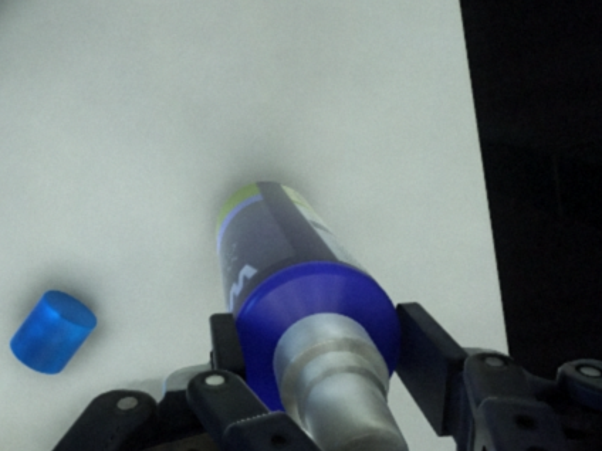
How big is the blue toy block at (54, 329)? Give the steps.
Real size ≈ 4.2 cm
Endpoints: (27, 367), (77, 299)
Apparent size = √((77 - 27)² + (367 - 299)²) = 84 px
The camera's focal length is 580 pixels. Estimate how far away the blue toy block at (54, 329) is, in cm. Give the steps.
Depth = focal length · real size / apparent size = 580 · 4.2 / 84 = 29.0 cm
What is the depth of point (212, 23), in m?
0.28
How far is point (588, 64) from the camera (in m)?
1.05
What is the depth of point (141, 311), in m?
0.32
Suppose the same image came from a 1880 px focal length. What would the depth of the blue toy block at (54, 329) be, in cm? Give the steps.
Depth = focal length · real size / apparent size = 1880 · 4.2 / 84 = 94.0 cm
